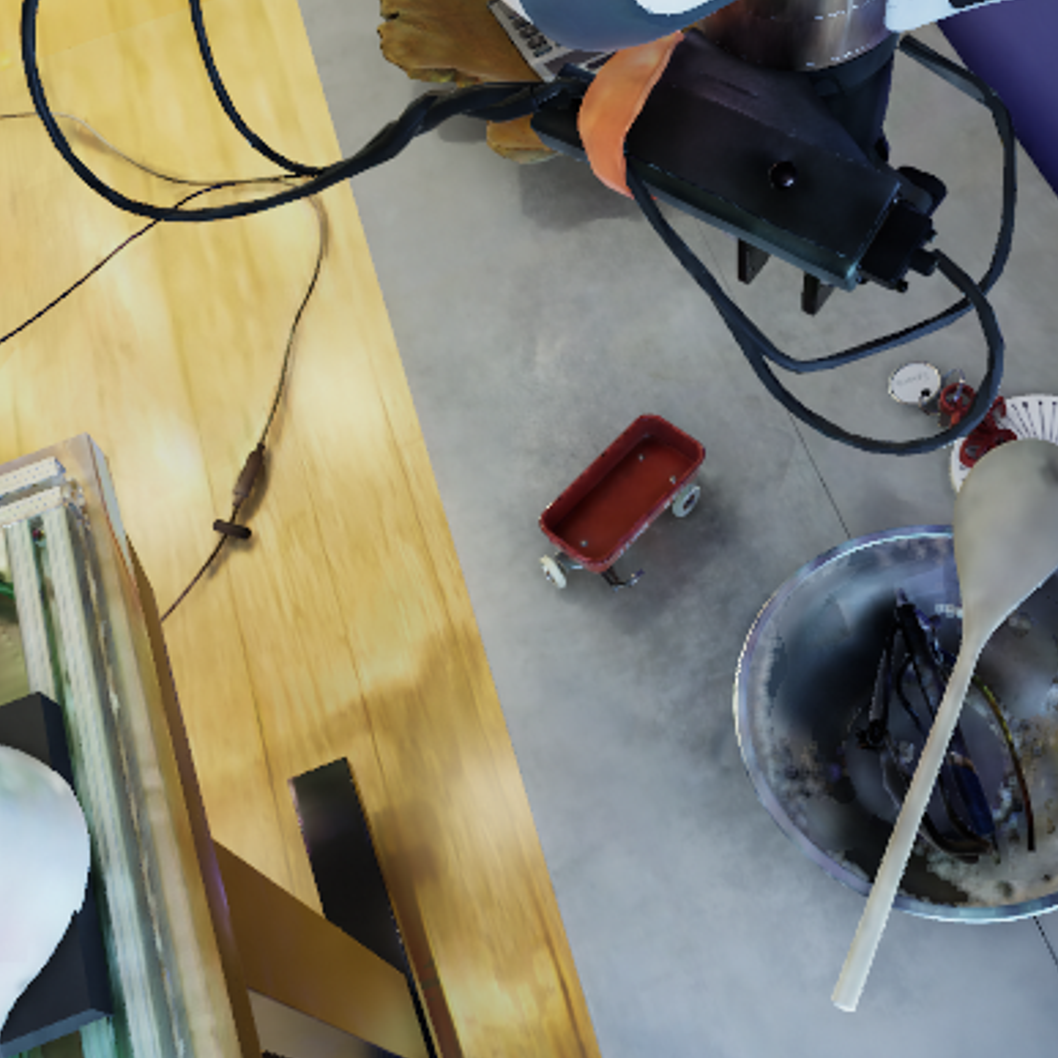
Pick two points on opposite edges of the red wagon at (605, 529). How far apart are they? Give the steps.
Real span ≈ 11.7 cm
Edge pixels: (552, 583), (695, 440)
Span in the image = √((695 − 552)² + (583 − 440)²) = 202 px
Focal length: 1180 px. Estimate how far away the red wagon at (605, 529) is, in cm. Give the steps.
Depth = focal length × real span / span in the image = 1180 × 11.7 / 202 = 68.3 cm
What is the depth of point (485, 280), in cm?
81.7
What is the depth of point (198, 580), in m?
1.639
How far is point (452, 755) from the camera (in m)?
1.466
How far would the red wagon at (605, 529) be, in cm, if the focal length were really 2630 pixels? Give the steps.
Depth = focal length × real span / span in the image = 2630 × 11.7 / 202 = 152.3 cm
